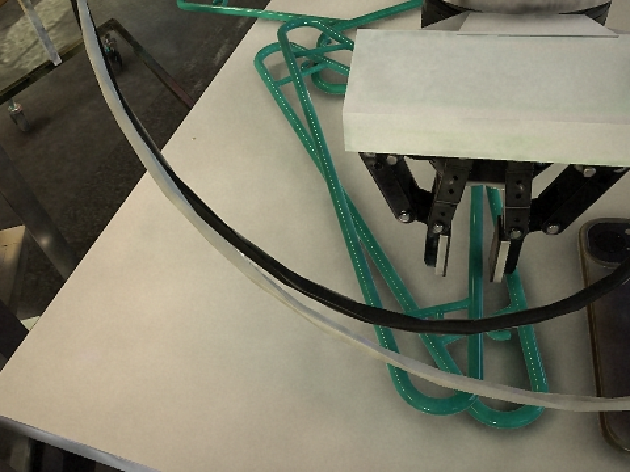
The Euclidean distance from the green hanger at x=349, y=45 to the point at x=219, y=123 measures 13.5 cm.
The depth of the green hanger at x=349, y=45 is 55.2 cm.
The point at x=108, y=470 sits 106.0 cm from the camera.
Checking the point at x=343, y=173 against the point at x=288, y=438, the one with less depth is the point at x=288, y=438.
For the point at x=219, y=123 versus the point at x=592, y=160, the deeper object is the point at x=219, y=123.
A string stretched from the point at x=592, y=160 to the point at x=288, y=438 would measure 22.4 cm.
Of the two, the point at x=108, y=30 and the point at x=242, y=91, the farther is the point at x=108, y=30.
